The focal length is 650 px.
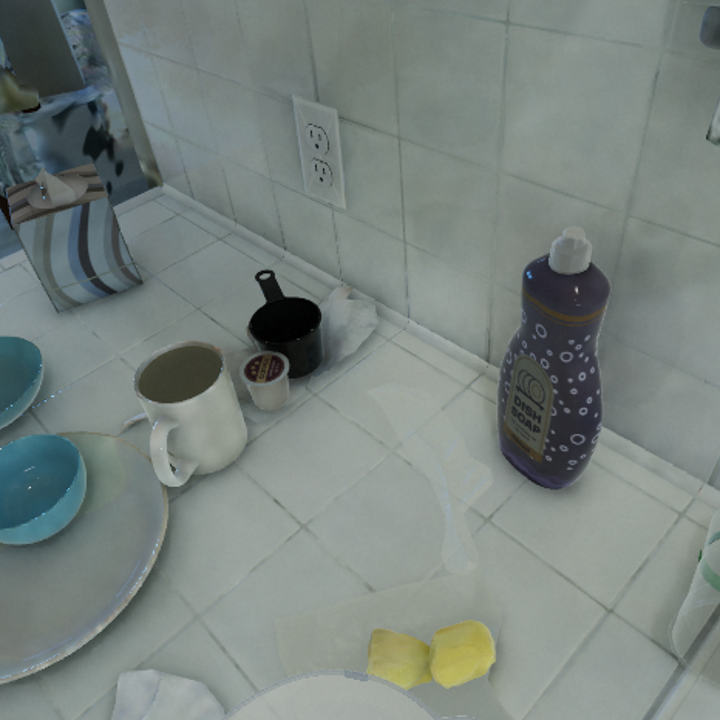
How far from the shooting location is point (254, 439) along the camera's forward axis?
25.24 inches

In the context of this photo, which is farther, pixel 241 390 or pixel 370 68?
pixel 241 390

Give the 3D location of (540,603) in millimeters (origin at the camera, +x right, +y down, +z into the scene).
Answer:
(136, 184, 496)

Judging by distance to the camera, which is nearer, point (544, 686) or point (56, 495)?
point (544, 686)

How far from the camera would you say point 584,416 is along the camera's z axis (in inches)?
19.48

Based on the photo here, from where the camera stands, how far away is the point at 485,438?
0.616 metres

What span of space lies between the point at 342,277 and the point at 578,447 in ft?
1.245

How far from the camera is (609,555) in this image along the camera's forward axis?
52.0 cm

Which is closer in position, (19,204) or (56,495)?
(56,495)

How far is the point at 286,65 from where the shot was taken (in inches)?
25.63

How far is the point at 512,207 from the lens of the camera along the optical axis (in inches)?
21.16

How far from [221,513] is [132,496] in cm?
8.6

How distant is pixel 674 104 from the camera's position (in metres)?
0.399

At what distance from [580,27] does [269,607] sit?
1.542 feet

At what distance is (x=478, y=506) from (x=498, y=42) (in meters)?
0.367

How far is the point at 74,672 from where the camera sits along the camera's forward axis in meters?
0.488

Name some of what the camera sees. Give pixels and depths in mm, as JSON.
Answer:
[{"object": "small blue cup", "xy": [19, 498], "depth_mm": 594}, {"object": "white mug", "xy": [213, 431], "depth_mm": 581}, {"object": "coffee pod", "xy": [257, 371], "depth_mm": 639}, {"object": "purple dish soap bottle", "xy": [540, 427], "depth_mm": 530}, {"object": "striped box", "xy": [73, 252], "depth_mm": 784}]

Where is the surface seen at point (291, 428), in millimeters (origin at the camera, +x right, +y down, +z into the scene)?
(-69, 69, 646)
